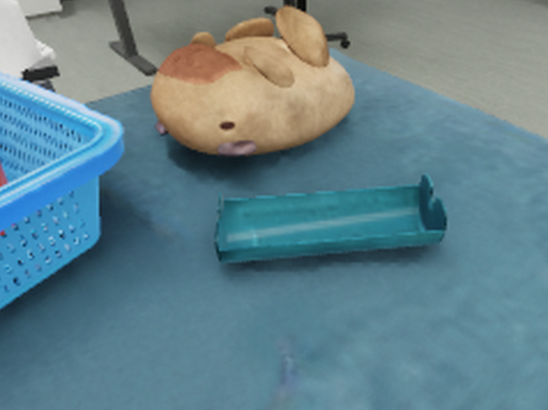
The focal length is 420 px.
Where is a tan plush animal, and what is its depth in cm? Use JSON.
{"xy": [242, 93], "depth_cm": 37.7}
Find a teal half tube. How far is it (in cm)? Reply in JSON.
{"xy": [376, 226], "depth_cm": 35.9}
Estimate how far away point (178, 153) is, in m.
0.46
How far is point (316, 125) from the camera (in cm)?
43.4
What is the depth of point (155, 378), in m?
0.26
